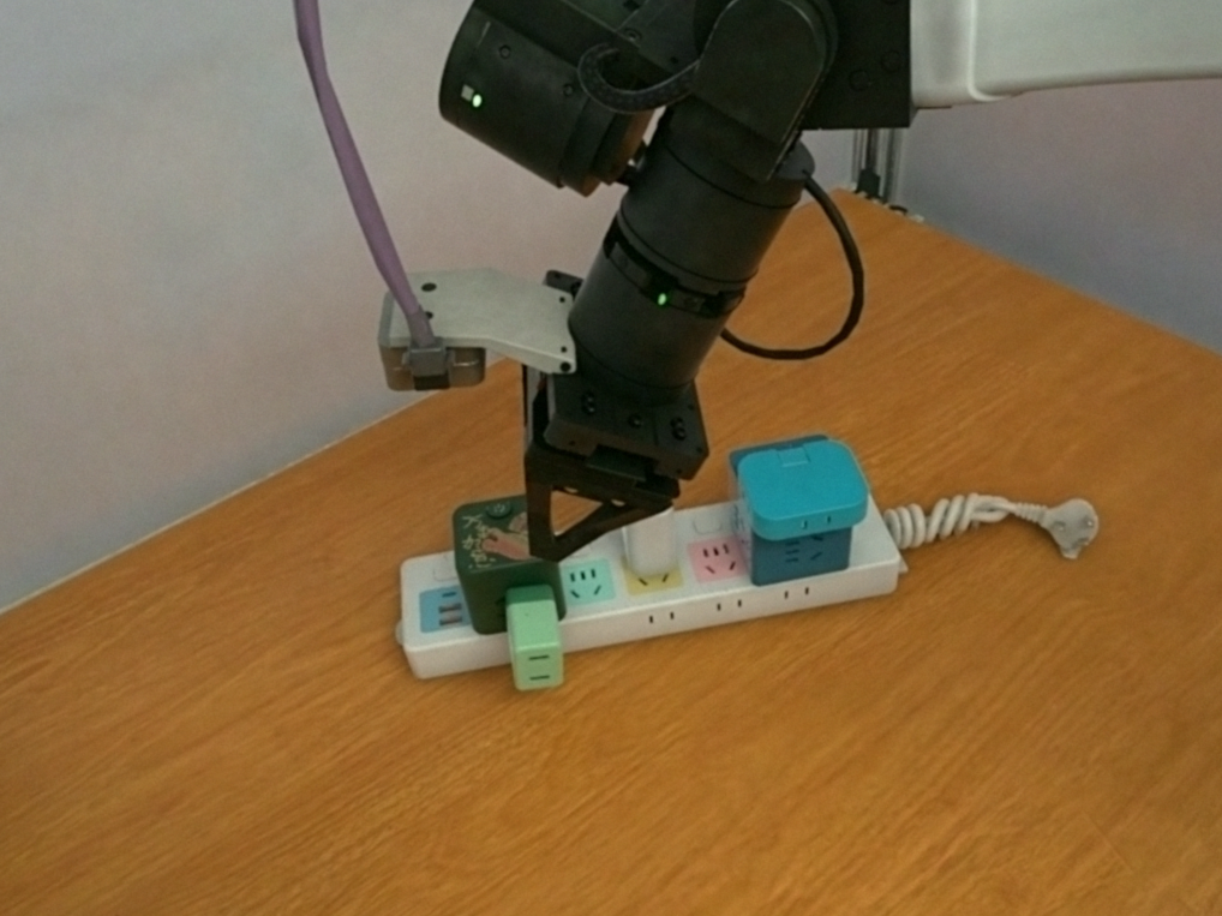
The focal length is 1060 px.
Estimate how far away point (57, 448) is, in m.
0.705
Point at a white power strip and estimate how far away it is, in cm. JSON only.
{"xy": [592, 574], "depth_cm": 65.2}
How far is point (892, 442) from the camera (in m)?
0.752
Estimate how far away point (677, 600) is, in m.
0.628
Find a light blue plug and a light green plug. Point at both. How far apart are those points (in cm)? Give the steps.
Light blue plug: at (828, 501), depth: about 56.6 cm
Light green plug: at (541, 651), depth: about 56.6 cm
Offset across the image: about 17.3 cm
Depth offset = 56.6 - 56.6 = 0.0 cm
Straight-line distance = sqrt(offset across the image^2 + depth offset^2) = sqrt(17.3^2 + 0.0^2) = 17.3 cm
